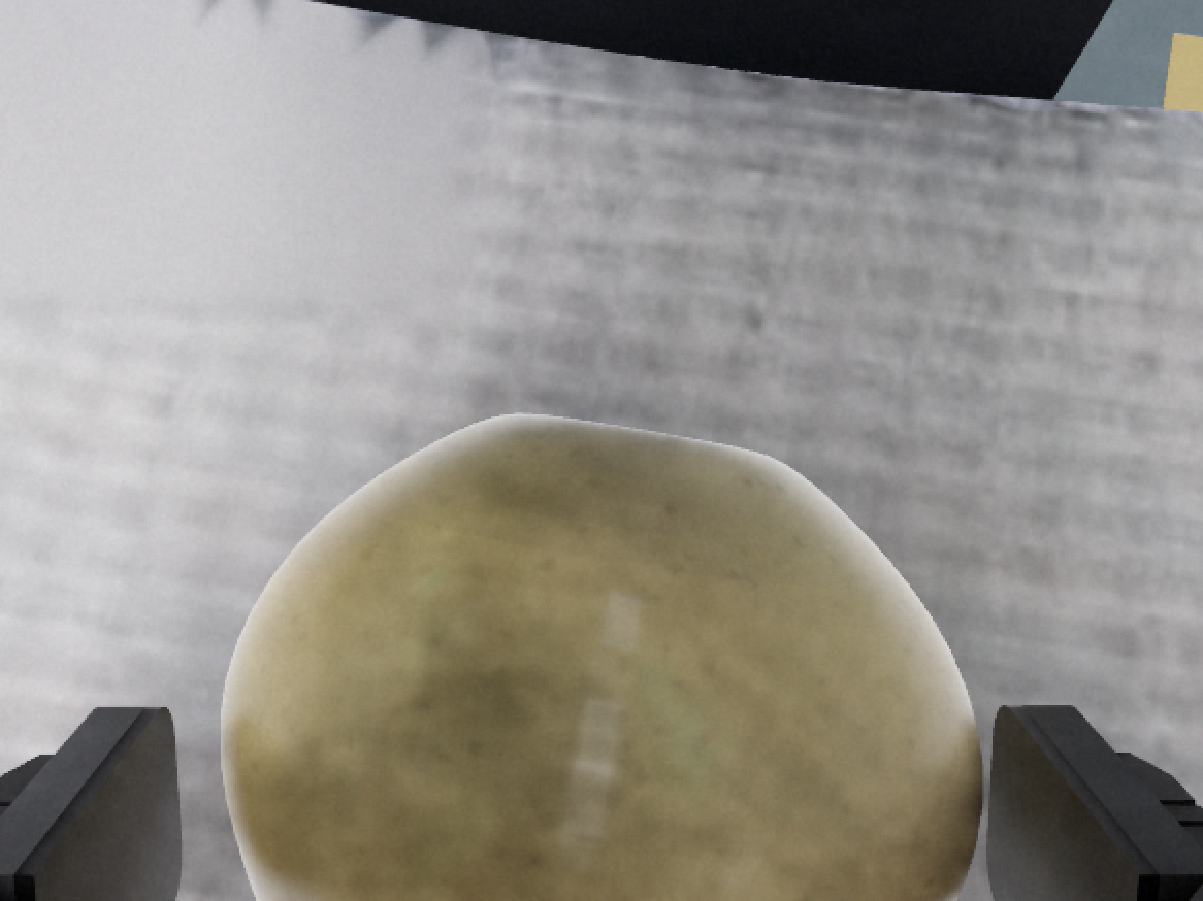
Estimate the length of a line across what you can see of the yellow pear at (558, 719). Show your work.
Real size ≈ 7.0 cm
Endpoints: (221, 719), (976, 719)
Size in the image = 976 − 221 = 755 px
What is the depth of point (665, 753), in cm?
11.2
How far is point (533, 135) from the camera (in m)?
0.21
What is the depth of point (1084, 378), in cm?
20.0
